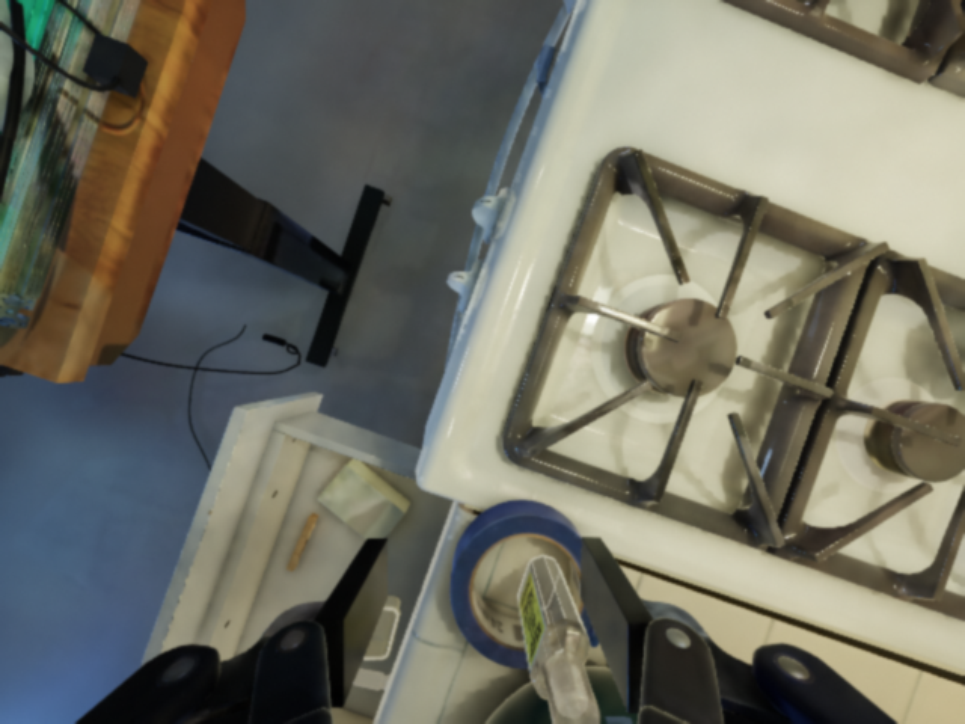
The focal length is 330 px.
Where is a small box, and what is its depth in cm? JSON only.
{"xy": [373, 501], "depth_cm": 40.2}
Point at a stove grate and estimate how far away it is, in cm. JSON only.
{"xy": [891, 272], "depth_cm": 25.7}
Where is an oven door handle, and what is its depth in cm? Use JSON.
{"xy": [505, 153], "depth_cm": 42.7}
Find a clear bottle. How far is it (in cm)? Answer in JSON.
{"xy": [542, 620], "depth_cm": 19.8}
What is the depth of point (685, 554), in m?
0.26
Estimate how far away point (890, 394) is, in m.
0.30
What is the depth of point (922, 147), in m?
0.27
